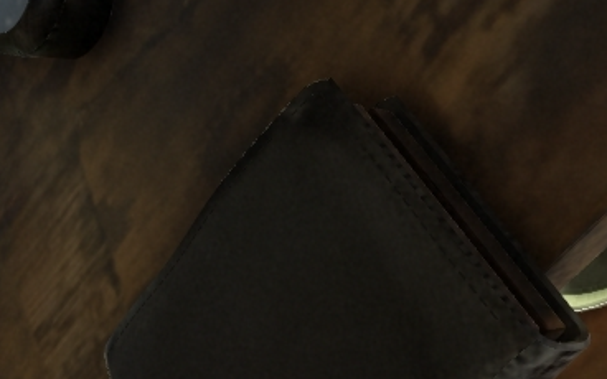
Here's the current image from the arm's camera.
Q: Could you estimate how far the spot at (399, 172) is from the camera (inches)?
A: Around 7.3 inches.
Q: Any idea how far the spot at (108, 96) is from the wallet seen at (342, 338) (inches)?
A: They're about 5.2 inches apart.
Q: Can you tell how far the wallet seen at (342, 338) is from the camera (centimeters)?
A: About 18.8 centimeters.
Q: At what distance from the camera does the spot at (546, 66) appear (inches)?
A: Approximately 7.5 inches.
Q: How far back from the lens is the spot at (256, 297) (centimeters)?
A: 20.8 centimeters, roughly.
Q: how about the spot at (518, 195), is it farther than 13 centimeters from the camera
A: yes
